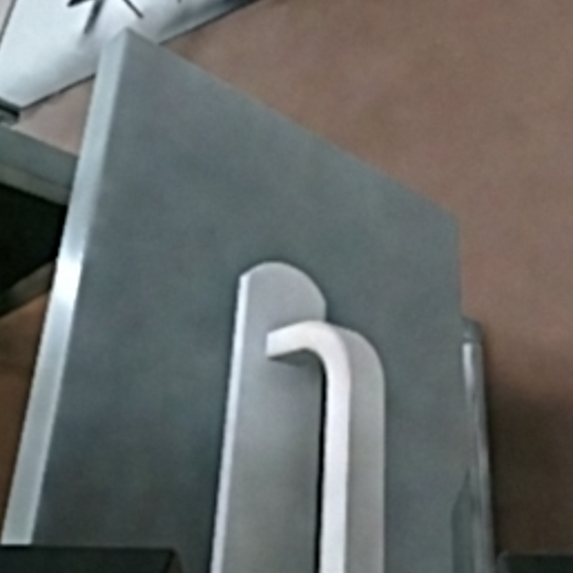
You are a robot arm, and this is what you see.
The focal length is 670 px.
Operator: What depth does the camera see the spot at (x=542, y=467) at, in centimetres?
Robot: 38.2 cm.
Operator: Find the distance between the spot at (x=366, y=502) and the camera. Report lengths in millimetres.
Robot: 147 mm.
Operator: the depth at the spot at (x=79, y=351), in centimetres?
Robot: 15.1 cm.
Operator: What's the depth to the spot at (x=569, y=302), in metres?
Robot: 0.396 m.
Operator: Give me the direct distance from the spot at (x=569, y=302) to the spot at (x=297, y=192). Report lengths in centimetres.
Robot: 25.7 cm.
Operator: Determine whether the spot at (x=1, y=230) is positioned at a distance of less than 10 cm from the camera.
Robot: Nope.
